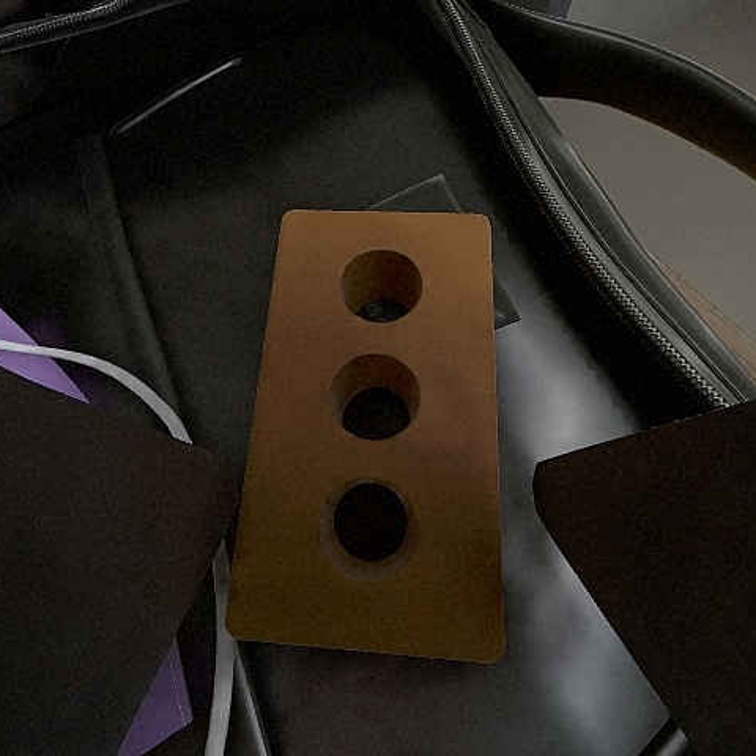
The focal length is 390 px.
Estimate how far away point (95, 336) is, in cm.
13.5
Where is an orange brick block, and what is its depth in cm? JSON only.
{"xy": [463, 621], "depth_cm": 7.5}
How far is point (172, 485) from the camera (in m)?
0.066
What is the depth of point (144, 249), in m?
0.147
